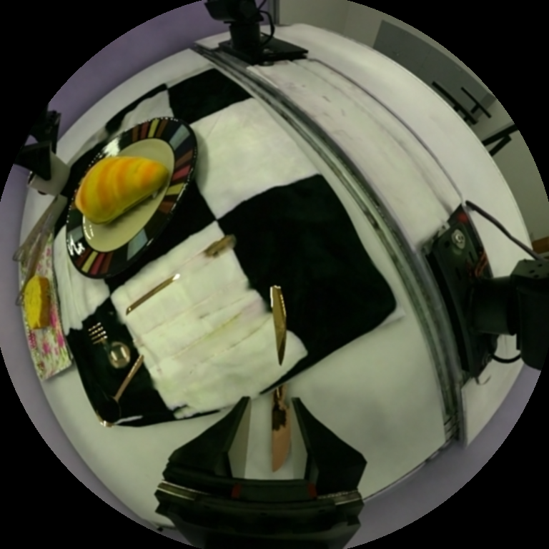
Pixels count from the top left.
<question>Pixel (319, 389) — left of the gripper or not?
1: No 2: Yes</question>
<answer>1: No</answer>
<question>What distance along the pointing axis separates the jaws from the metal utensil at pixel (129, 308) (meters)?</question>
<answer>0.030 m</answer>
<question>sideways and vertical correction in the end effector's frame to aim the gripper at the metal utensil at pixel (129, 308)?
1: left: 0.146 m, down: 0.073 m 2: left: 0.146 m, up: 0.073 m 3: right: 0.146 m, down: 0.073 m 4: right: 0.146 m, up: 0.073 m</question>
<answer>2: left: 0.146 m, up: 0.073 m</answer>
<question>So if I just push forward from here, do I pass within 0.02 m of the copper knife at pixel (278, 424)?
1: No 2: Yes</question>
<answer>1: No</answer>
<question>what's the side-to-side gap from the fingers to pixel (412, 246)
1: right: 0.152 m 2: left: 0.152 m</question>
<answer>1: right: 0.152 m</answer>
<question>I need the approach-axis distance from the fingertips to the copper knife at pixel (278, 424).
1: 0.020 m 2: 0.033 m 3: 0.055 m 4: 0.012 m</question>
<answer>2: 0.033 m</answer>
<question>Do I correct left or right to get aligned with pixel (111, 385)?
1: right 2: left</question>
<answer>2: left</answer>
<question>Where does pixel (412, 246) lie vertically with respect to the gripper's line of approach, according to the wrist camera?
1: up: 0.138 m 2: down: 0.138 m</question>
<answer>1: up: 0.138 m</answer>
